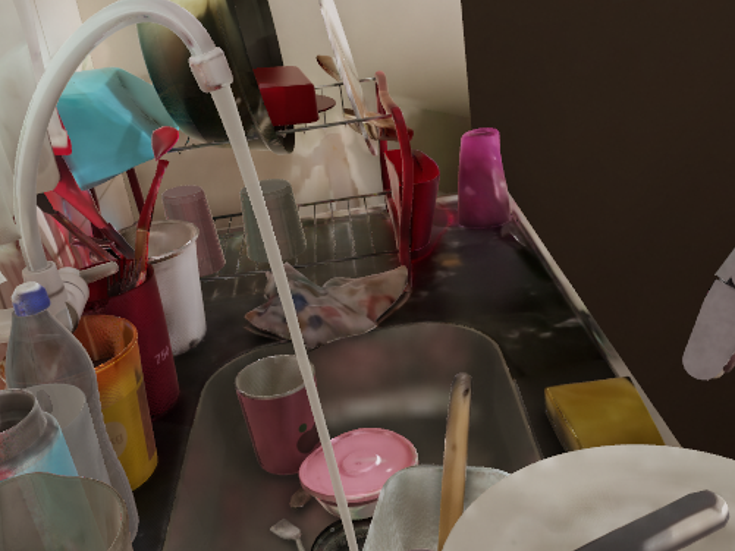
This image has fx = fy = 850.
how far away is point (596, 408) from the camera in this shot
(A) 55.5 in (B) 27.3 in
(B)
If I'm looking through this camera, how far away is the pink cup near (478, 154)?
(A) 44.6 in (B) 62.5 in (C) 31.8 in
(A)
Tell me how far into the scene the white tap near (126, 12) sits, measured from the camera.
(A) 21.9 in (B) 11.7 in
(A)
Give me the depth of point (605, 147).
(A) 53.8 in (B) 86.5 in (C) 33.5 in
(A)
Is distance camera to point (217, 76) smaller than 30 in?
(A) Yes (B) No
(A)
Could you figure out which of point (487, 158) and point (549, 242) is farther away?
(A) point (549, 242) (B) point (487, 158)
(A)
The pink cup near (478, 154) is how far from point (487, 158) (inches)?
0.5 in
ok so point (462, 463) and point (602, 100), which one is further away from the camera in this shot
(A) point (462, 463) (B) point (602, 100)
(B)
